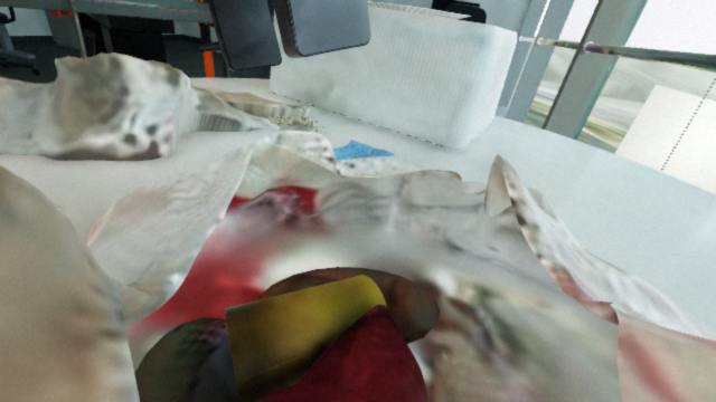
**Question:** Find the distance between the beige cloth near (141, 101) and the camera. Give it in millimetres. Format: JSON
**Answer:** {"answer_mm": 304}

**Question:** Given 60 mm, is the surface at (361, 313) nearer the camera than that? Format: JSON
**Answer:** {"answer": false}

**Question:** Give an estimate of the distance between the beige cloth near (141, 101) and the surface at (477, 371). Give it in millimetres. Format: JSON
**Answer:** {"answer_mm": 354}

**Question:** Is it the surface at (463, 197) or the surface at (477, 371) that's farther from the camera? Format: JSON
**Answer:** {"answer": "surface at (463, 197)"}

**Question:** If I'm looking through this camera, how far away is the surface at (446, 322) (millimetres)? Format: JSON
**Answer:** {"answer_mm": 188}

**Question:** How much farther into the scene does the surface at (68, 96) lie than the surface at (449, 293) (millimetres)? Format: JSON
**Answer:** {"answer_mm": 87}

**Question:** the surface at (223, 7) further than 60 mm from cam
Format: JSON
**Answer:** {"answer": true}

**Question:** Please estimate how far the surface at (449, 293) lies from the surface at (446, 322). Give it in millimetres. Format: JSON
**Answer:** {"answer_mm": 25}

